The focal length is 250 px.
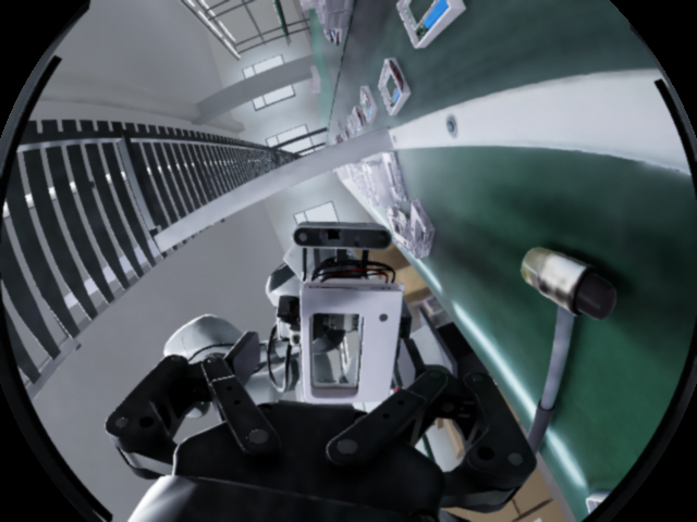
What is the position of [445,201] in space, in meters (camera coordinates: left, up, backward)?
(-0.128, 0.078, -0.312)

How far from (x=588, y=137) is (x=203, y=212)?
22.49 inches

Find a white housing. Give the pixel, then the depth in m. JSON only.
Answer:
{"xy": [437, 24], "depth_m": 0.138}

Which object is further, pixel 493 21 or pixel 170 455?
pixel 493 21

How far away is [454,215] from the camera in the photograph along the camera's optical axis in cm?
30.1

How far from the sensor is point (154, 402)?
0.216 ft

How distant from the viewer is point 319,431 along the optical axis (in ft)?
0.229

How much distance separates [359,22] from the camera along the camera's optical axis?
12.11 inches

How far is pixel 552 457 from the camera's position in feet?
0.491

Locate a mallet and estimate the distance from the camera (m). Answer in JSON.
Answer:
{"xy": [567, 276], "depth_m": 0.105}

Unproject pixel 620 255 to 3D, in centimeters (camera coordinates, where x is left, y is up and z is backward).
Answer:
(-14.6, 0.3, -8.0)

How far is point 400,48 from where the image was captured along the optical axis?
0.243 m

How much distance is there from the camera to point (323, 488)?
0.047 m

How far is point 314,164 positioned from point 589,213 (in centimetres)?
43.1

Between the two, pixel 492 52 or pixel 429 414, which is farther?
pixel 492 52

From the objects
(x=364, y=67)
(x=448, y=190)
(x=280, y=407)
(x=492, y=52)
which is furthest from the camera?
(x=364, y=67)

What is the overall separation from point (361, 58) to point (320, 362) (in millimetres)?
727

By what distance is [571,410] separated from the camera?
0.131 metres

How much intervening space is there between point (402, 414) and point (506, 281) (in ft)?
0.679
